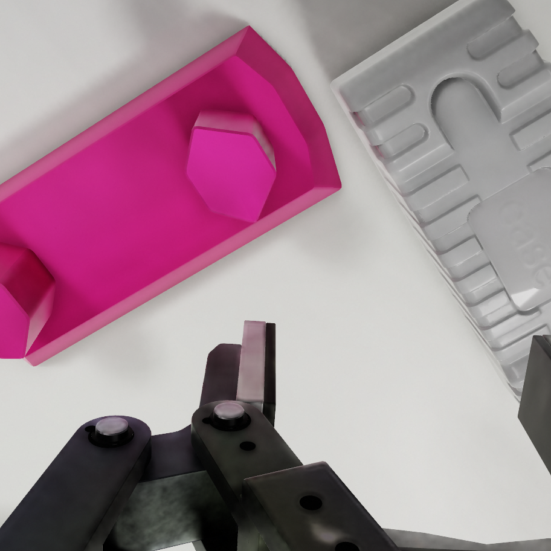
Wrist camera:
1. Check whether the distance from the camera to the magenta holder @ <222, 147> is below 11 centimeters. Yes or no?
No
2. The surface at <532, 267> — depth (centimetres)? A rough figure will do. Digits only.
22
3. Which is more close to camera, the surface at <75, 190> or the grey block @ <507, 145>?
grey block @ <507, 145>
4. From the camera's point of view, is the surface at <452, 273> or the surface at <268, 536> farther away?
surface at <452, 273>
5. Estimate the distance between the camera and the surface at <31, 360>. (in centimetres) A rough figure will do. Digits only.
28
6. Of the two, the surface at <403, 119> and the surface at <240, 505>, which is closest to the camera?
surface at <240, 505>
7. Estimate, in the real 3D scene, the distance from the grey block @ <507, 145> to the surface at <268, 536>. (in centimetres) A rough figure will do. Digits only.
16
